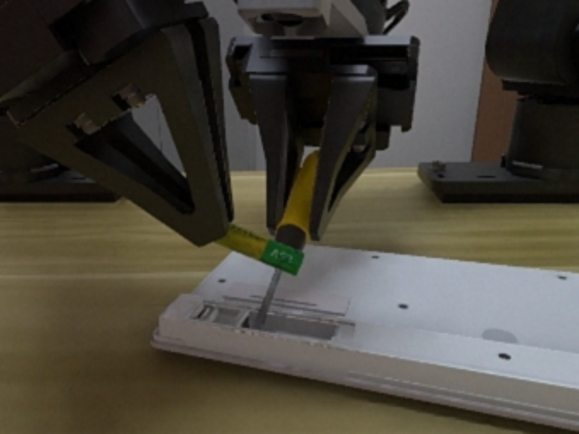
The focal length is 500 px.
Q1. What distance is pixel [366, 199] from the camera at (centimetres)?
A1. That's 44.0 centimeters.

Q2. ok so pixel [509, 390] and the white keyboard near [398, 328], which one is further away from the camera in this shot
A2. The white keyboard near [398, 328] is farther.

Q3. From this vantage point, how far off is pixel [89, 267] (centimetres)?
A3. Looks like 30.6 centimeters.

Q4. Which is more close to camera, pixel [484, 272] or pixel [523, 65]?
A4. That would be pixel [484, 272].

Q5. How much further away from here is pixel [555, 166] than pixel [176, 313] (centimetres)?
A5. Pixel [555, 166] is 20.2 centimeters farther back.

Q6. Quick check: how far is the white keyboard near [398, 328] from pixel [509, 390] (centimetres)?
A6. About 4.4 centimeters.

